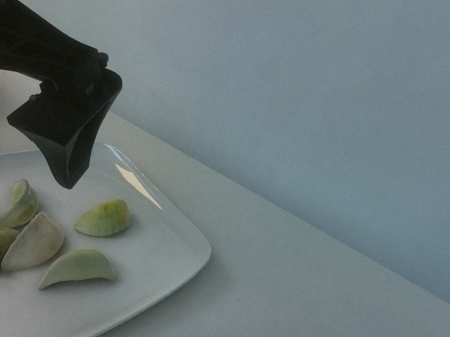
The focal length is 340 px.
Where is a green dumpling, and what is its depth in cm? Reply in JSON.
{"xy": [22, 191], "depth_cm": 30.7}
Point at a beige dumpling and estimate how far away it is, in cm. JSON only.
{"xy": [49, 239], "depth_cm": 28.3}
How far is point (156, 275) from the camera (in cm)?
30.7
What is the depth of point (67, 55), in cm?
14.6
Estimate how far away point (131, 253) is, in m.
0.320
